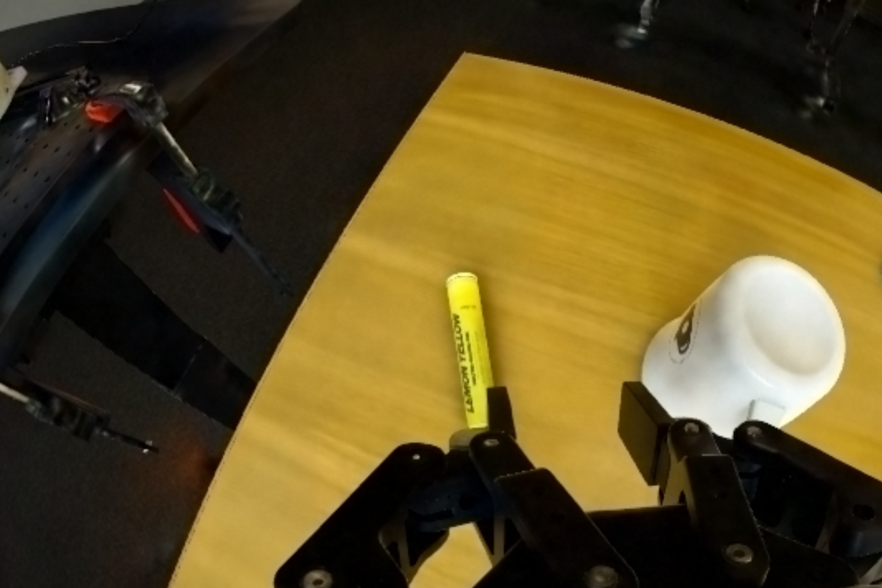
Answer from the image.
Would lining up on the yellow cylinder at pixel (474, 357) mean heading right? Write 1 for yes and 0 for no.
0

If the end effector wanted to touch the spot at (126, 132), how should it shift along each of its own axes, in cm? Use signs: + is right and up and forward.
[-28.5, 13.8, 13.8]

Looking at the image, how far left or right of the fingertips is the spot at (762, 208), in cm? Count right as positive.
20.6

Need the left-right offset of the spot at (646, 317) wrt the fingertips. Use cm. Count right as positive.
7.8

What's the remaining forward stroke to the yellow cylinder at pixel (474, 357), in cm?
8.7

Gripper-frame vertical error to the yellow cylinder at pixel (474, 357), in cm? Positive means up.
-1.0

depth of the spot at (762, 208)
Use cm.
33.1

